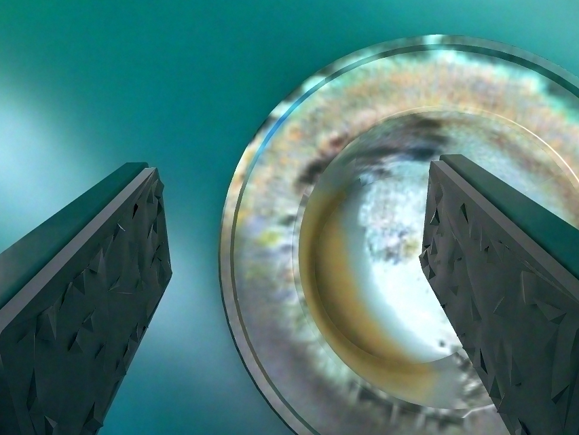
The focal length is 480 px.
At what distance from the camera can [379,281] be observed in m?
0.126

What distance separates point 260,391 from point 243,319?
14mm

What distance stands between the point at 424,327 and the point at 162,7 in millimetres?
124

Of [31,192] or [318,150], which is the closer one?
[318,150]

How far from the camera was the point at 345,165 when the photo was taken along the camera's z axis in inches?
4.48

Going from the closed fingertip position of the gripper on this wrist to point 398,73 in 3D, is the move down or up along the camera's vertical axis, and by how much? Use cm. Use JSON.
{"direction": "up", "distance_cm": 3.2}

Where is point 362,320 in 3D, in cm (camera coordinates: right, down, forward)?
(1.9, 2.7, 12.4)

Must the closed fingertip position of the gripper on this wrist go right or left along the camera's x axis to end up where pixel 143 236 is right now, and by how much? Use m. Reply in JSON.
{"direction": "left", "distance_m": 0.024}

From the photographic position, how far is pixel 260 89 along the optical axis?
0.484ft

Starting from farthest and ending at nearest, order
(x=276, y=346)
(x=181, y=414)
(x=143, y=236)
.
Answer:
1. (x=181, y=414)
2. (x=276, y=346)
3. (x=143, y=236)

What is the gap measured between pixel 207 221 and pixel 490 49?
0.283ft

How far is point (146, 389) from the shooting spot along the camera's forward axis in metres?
0.135

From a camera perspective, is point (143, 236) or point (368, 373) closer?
point (143, 236)

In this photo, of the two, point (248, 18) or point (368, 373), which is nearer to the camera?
point (368, 373)

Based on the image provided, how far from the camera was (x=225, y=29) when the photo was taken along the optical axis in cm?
15.1

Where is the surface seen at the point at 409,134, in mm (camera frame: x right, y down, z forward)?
(28, -20, 114)

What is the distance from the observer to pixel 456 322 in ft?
0.237

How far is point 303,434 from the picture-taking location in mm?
94

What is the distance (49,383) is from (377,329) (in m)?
0.091

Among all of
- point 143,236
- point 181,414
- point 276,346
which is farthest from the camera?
point 181,414

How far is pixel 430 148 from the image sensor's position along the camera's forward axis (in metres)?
0.119

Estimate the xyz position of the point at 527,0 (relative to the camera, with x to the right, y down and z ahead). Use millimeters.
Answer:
(74, -68, 150)

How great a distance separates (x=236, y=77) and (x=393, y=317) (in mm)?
85

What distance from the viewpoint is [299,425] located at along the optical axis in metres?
0.094

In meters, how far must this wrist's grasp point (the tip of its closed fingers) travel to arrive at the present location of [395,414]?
0.044

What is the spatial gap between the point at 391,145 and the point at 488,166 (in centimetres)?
2.5

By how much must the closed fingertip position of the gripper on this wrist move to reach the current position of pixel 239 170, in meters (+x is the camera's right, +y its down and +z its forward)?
(-0.012, -0.010, 0.011)
